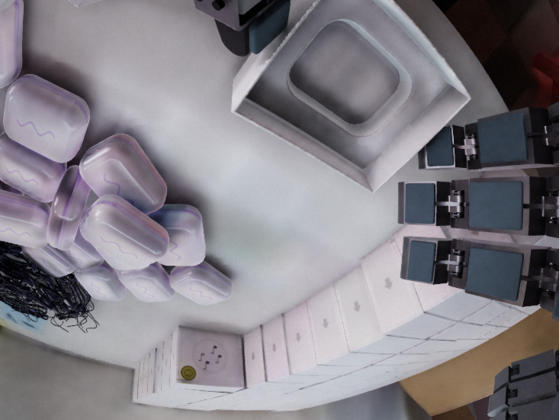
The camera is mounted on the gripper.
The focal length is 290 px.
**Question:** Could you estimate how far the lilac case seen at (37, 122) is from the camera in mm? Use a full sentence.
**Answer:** The scene depth at the lilac case seen at (37, 122) is 126 mm.

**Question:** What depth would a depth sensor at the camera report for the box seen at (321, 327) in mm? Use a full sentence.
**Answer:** Relative to the camera, the box seen at (321, 327) sits at a depth of 315 mm.

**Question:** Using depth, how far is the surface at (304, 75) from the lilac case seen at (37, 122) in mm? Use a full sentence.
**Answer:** The lilac case seen at (37, 122) lies at a distance from the surface at (304, 75) of about 160 mm.

